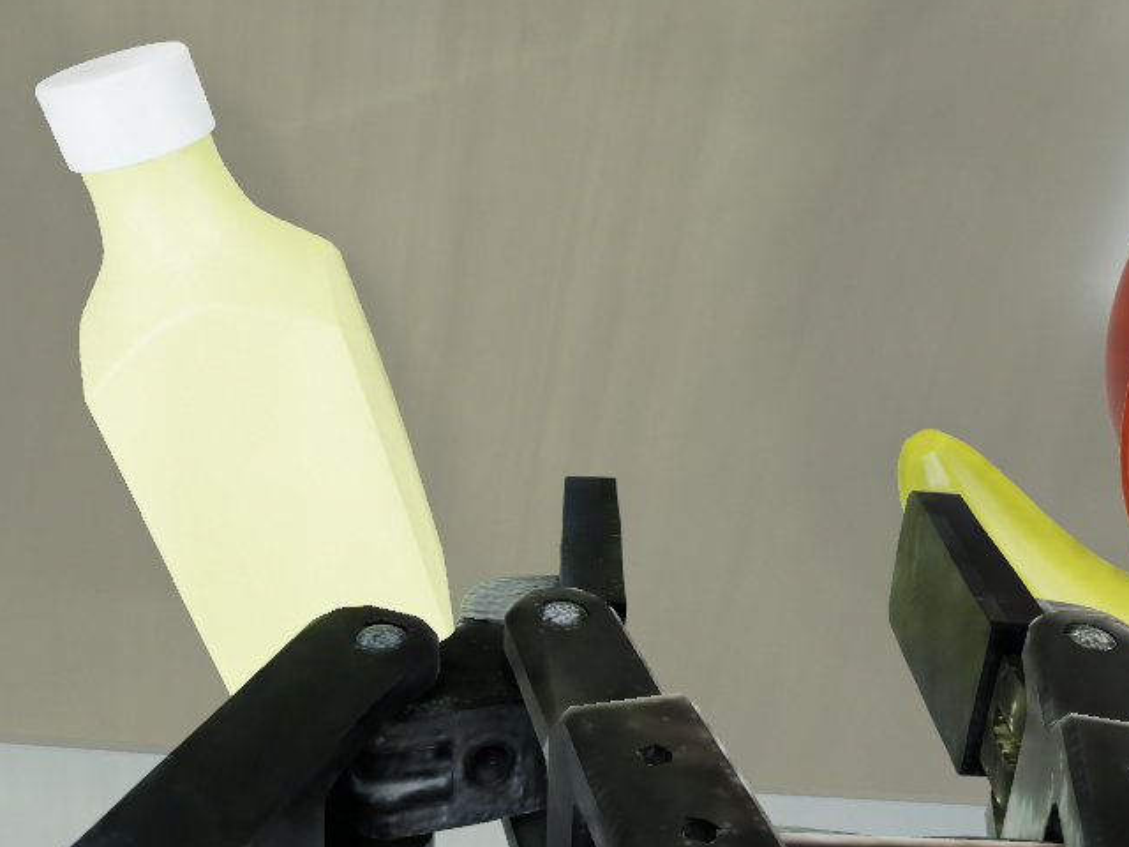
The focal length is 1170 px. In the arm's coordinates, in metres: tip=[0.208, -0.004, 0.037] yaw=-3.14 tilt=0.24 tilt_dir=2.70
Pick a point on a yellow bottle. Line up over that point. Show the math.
Yellow bottle: at (253, 484)
Going straight down, the gripper lands at: (586, 284)
Gap right in the picture ≈ -0.074 m
Gap up in the picture ≈ -0.023 m
Picture right, in the arm's axes = (cos(yaw), sin(yaw)) = (cos(-3.14), sin(-3.14)) = (-1.000, -0.002)
Picture up, in the arm's axes = (-sin(yaw), cos(yaw)) = (0.002, -1.000)
Move = gap right · picture right + gap up · picture up = -0.074 · (-1.000, -0.002) + (-0.023) · (0.002, -1.000) = (0.074, 0.023) m
Goal = tip + move = (0.208, -0.004) + (0.074, 0.023) = (0.282, 0.019) m
Distance to move = √(0.074² + 0.023²) = 0.077 m
Lined up before moving (within 0.02 m)? 0.077 ≥ 0.02, so no
